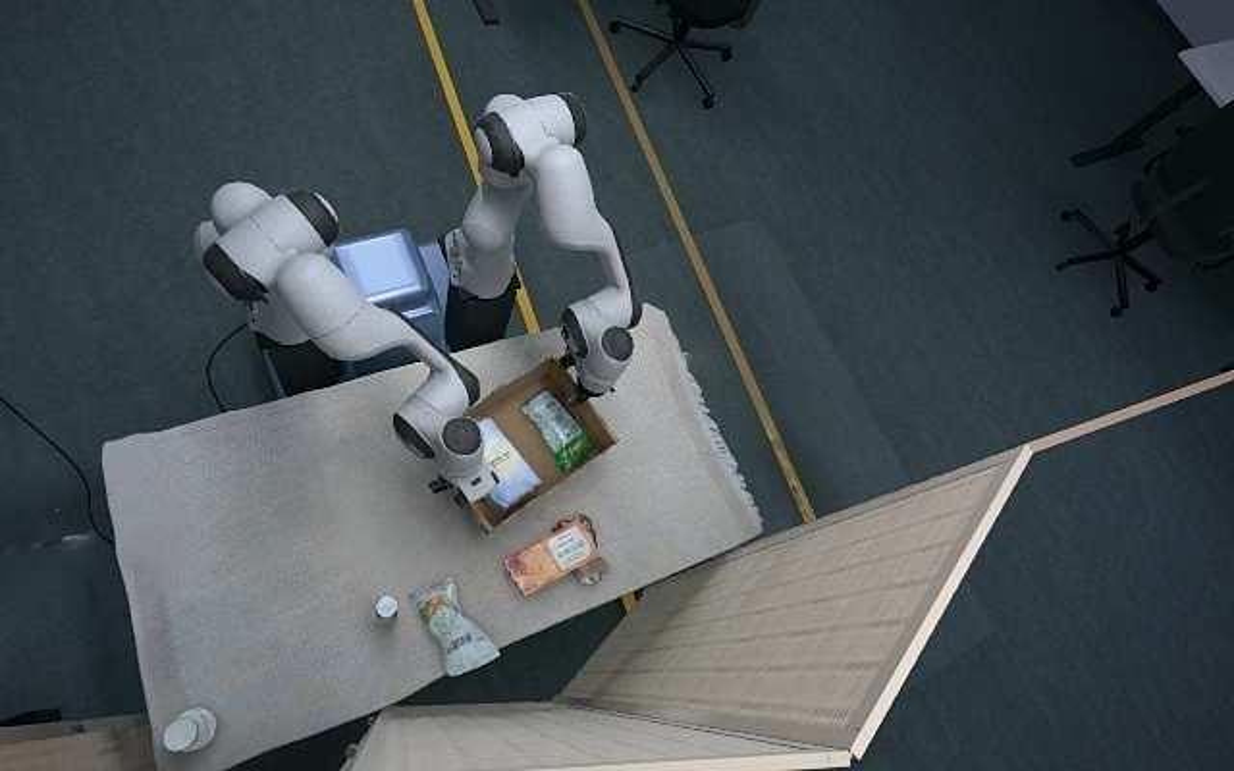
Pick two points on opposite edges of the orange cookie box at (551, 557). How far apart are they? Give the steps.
Real span: about 20.1 cm
Opposite edges: (513, 579), (589, 536)
Span in the image = sqrt((589 - 513)^2 + (579 - 536)^2) = 87 px
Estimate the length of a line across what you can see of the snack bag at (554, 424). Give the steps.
Real span: about 20.1 cm
Opposite edges: (534, 395), (580, 462)
Span in the image = sqrt((580 - 534)^2 + (462 - 395)^2) = 81 px
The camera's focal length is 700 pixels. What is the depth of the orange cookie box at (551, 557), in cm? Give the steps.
Depth = focal length * real span / span in the image = 700 * 20.1 / 87 = 161.7 cm
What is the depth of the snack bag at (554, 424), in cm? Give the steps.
Depth = focal length * real span / span in the image = 700 * 20.1 / 81 = 173.7 cm
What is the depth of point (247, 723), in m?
1.405
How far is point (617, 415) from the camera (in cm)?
187.5
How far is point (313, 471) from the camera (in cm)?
161.6
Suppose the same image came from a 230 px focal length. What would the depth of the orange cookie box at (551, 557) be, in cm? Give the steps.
Depth = focal length * real span / span in the image = 230 * 20.1 / 87 = 53.1 cm
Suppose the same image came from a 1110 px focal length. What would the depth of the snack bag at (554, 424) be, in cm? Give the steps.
Depth = focal length * real span / span in the image = 1110 * 20.1 / 81 = 275.4 cm
